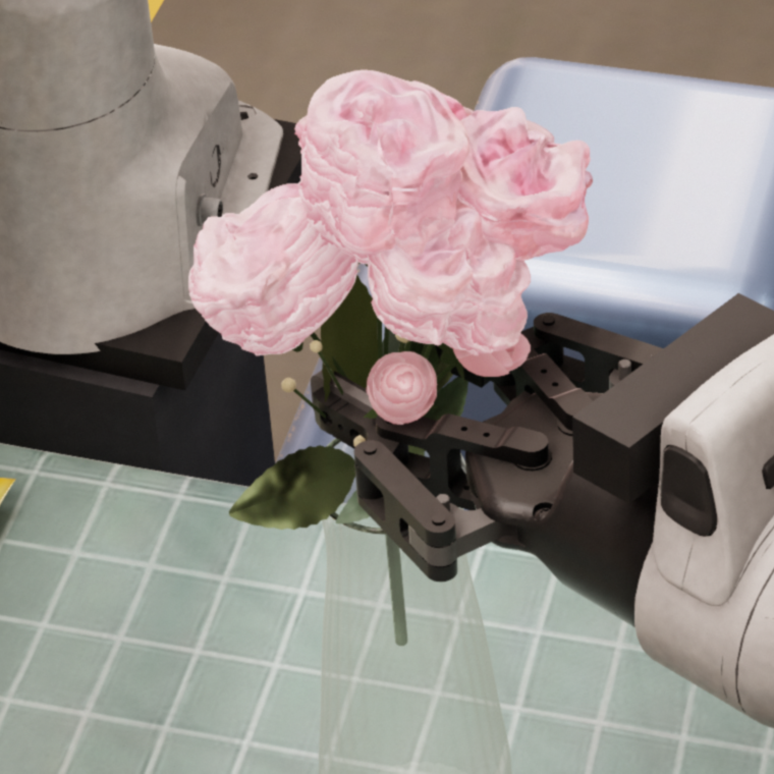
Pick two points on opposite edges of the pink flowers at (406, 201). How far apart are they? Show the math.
Physical size: about 11.8 cm
Opposite edges: (323, 378), (455, 99)
Size in pixels = sqrt((455 - 323)^2 + (378 - 99)^2) = 309 px
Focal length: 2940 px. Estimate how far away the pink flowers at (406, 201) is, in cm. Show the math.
Depth = focal length * physical size / size in pixels = 2940 * 11.8 / 309 = 112.3 cm
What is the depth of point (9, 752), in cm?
138.0
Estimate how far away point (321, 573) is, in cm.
145.3
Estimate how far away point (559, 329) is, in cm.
114.2
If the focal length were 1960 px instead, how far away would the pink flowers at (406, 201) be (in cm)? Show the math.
Depth = focal length * physical size / size in pixels = 1960 * 11.8 / 309 = 74.8 cm
